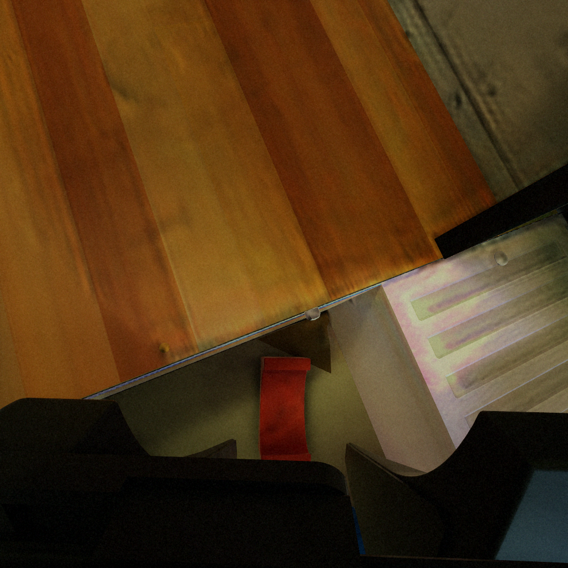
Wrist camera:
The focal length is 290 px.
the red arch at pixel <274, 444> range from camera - 18 centimeters
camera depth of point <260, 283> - 12 centimeters
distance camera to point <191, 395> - 19 centimeters
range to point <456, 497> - 6 centimeters
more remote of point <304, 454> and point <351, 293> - Point <304, 454>
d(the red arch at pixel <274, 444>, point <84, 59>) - 23 centimeters
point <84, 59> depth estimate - 14 centimeters
